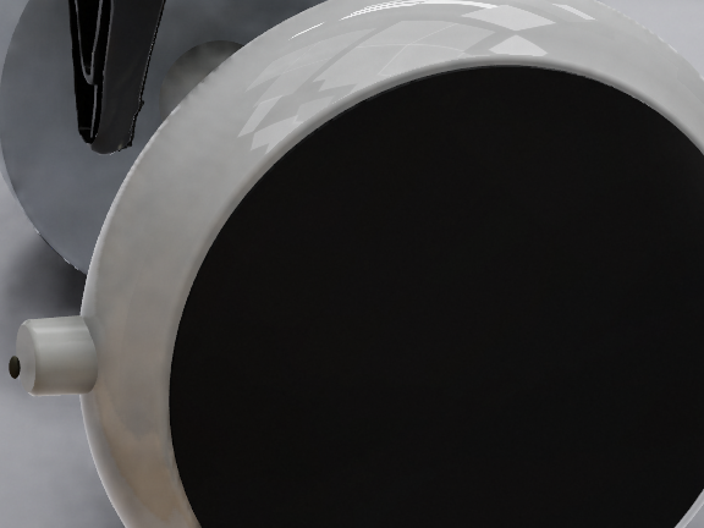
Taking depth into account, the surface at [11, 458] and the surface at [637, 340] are 140 mm apart.
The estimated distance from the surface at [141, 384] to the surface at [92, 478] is 102 mm.
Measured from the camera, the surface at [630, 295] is 530 mm away.
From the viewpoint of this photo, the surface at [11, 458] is 615 mm away.
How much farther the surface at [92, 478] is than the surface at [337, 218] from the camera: 102 mm.
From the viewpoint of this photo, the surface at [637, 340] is 534 mm away.
